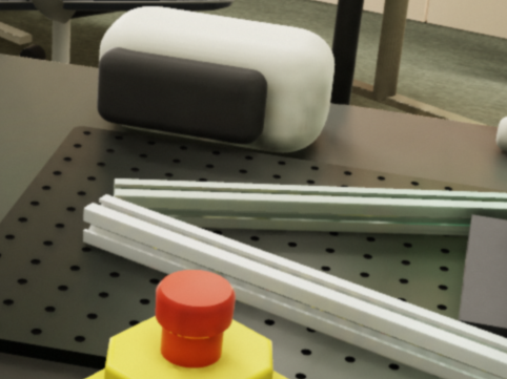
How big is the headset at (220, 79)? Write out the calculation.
True size ≈ 17.8 cm
Edge pixels: (99, 61), (331, 96)
Size in pixels = √((331 − 99)² + (96 − 61)²) = 235 px
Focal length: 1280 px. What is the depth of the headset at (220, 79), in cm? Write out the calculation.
Depth = focal length × true size ÷ size in pixels = 1280 × 17.8 ÷ 235 = 97.0 cm
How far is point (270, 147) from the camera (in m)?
0.98
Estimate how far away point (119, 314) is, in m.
0.75
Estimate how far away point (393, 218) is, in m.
0.87
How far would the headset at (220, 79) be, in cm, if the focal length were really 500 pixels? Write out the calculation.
Depth = focal length × true size ÷ size in pixels = 500 × 17.8 ÷ 235 = 37.9 cm
